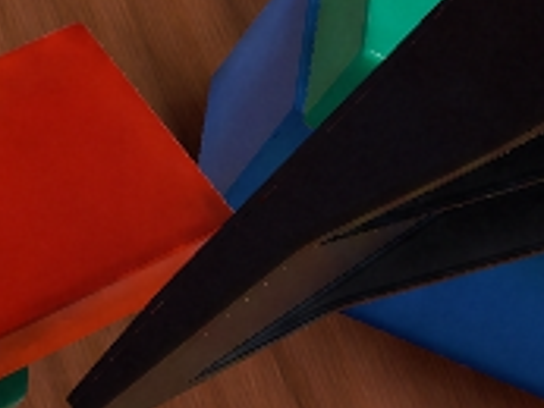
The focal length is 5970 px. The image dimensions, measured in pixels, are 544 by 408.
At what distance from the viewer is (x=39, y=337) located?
0.623m

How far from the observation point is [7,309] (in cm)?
61.5

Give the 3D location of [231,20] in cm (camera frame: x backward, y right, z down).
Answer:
(-73.7, -0.5, -2.3)

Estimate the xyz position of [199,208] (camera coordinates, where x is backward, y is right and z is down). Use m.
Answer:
(-0.636, -0.008, 0.000)

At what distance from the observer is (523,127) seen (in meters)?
0.556

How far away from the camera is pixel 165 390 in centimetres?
60.7

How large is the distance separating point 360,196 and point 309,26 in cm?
12.8

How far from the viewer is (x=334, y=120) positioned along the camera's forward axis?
57.2 centimetres

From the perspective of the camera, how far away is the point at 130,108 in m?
0.640

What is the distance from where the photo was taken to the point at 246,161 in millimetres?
699

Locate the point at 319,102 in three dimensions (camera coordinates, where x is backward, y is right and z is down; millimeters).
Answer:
(-684, 5, -12)

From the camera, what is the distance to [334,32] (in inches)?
27.13

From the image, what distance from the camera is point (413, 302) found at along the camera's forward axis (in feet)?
2.335
